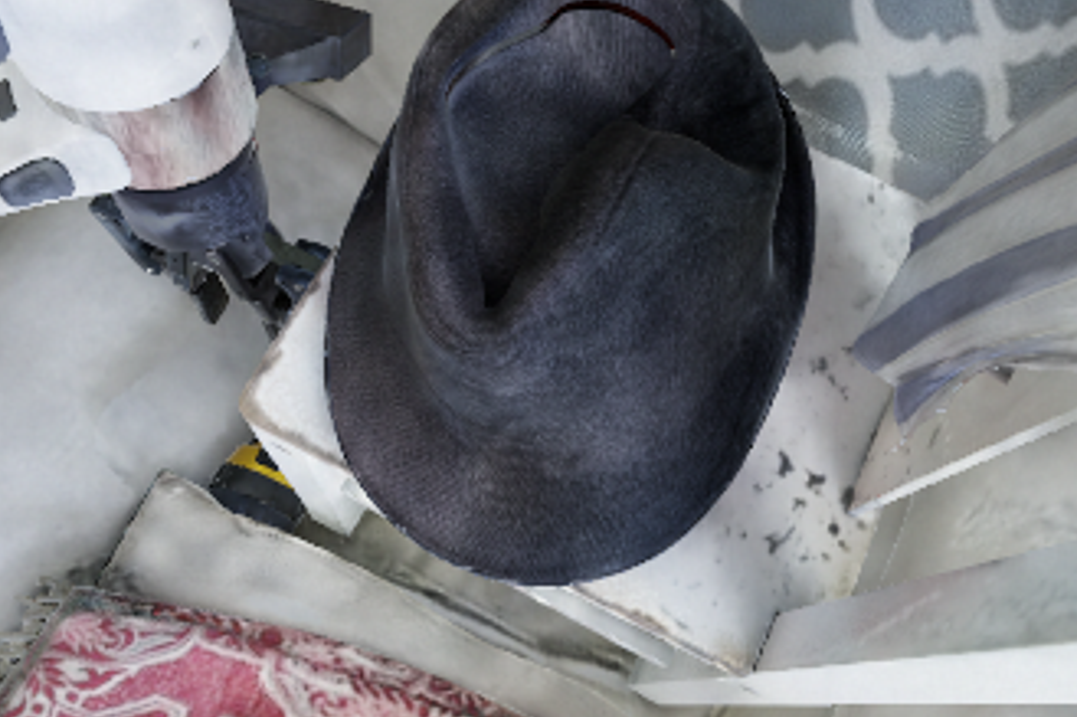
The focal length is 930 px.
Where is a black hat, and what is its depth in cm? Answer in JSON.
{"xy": [515, 351], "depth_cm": 29.5}
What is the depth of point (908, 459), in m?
0.391
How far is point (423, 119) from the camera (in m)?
0.316
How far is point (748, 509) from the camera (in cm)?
43.1
